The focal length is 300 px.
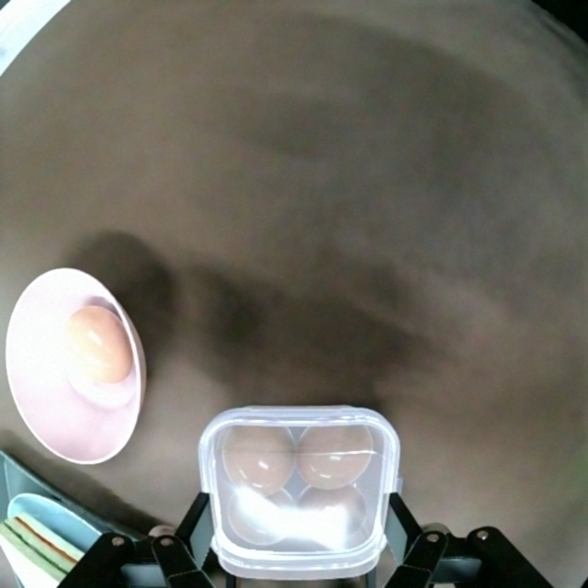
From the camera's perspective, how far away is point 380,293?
0.610 ft

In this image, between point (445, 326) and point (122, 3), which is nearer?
point (445, 326)

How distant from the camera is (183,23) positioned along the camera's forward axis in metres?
0.22

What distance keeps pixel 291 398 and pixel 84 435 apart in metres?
0.14

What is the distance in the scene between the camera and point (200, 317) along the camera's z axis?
0.605ft

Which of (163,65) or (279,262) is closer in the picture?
(279,262)

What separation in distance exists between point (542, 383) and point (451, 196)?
170 millimetres

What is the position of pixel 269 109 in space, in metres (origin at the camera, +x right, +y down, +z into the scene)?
(-0.019, -0.142, 0.201)

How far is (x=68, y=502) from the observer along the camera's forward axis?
14.8cm

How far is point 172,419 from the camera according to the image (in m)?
0.18

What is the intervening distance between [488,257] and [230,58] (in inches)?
10.84

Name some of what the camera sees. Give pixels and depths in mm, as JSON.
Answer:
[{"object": "egg", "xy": [100, 358], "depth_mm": 140}, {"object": "clear plastic container", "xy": [310, 493], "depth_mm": 108}]

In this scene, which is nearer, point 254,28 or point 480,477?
point 480,477

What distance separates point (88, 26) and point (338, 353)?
52.2 cm

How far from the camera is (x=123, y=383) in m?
0.17

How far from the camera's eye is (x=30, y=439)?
17.2 centimetres

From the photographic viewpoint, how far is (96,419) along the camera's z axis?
6.48 inches

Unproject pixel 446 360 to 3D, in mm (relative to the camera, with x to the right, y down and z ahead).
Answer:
(103, 45, 181)
